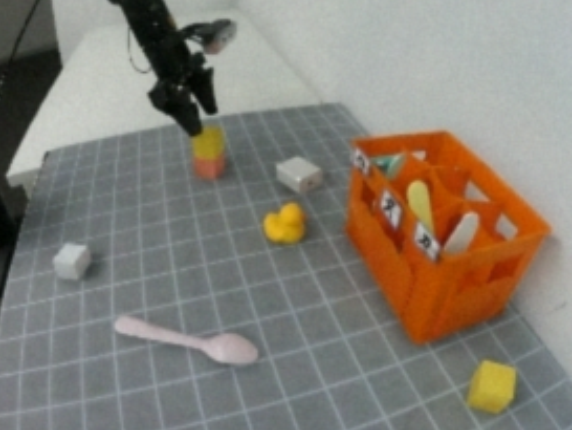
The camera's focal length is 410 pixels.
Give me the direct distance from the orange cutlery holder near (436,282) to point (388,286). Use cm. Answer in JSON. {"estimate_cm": 9.6}
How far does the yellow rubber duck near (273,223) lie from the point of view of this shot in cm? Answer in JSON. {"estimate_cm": 50.2}
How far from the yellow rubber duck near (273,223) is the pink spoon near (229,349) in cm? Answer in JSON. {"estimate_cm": 17.4}
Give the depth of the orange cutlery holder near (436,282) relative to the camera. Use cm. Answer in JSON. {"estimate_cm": 33.2}
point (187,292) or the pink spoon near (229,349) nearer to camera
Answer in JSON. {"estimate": "pink spoon near (229,349)"}
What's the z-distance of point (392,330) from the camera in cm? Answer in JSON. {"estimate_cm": 40.7}
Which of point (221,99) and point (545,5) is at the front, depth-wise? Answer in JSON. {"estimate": "point (545,5)"}
